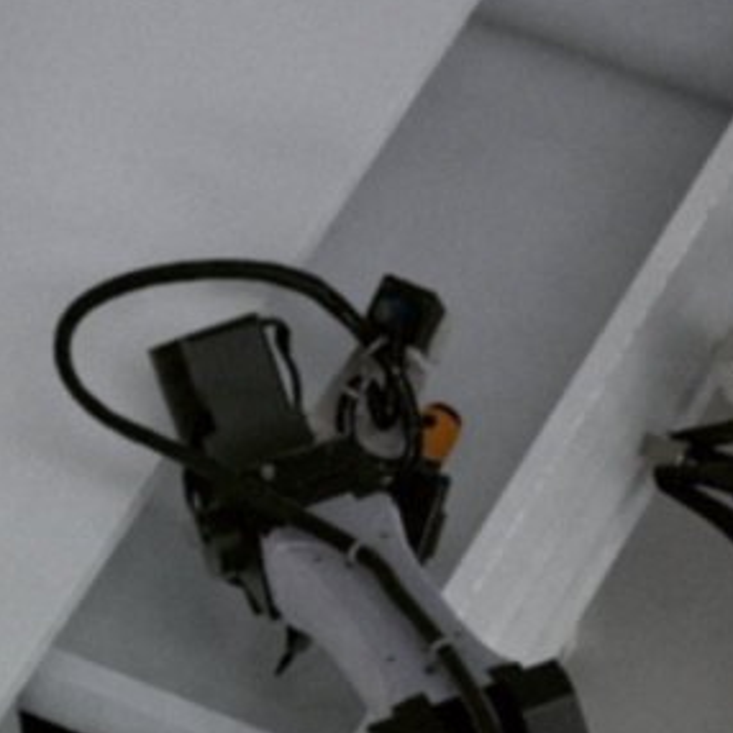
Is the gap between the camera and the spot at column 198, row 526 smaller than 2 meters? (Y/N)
N
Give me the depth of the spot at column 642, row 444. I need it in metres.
3.30
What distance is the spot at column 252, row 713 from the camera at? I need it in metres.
3.26
